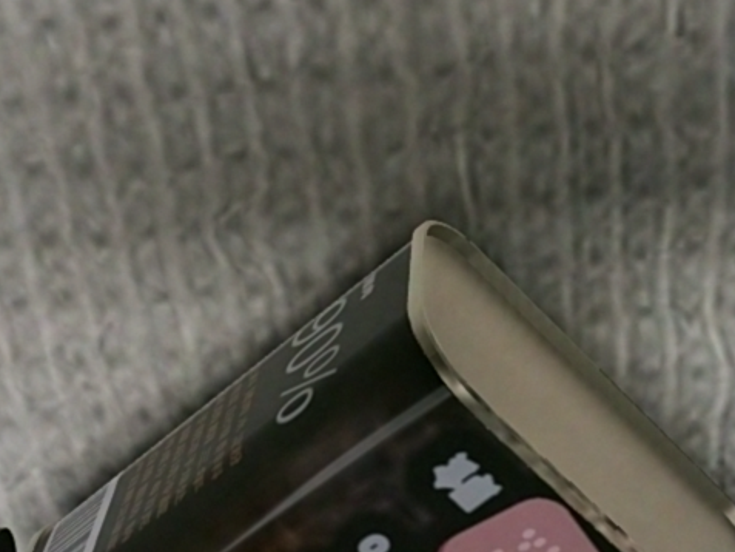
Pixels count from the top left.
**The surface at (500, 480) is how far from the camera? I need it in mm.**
around 185 millimeters

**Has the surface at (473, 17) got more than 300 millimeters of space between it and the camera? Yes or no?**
no

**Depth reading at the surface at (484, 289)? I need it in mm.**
around 216 millimeters

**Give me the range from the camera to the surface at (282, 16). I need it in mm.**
around 204 millimeters

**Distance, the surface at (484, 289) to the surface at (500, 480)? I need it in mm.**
around 40 millimeters

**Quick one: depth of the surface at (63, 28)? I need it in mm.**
around 206 millimeters

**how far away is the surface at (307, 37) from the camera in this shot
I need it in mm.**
around 205 millimeters

